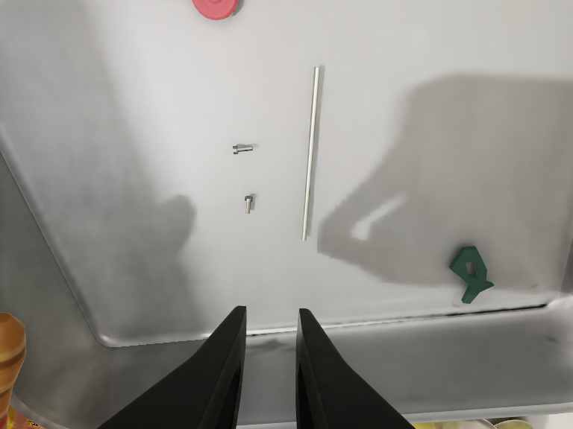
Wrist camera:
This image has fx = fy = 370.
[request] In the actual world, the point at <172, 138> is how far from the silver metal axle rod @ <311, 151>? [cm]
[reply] 4.8
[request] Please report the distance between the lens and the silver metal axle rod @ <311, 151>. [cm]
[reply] 12.6
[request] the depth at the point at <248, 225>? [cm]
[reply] 14.4
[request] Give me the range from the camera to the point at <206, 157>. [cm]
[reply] 13.2
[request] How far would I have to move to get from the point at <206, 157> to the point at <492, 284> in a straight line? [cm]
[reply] 12.2
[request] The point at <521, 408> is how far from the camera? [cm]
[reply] 13.7
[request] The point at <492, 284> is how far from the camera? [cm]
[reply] 14.9
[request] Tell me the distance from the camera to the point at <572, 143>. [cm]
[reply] 12.6
